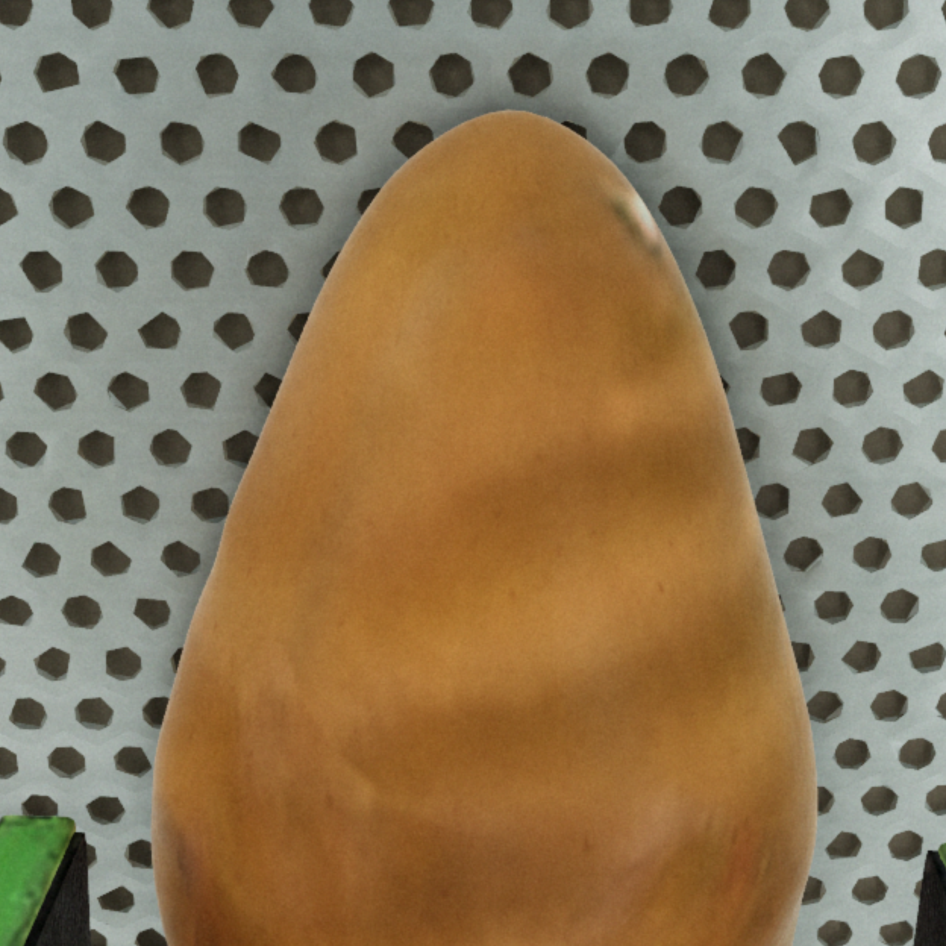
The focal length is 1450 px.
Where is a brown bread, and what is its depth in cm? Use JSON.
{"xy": [344, 743], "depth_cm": 13.4}
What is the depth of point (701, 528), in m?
0.14
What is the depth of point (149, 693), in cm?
17.6
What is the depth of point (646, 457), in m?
0.13
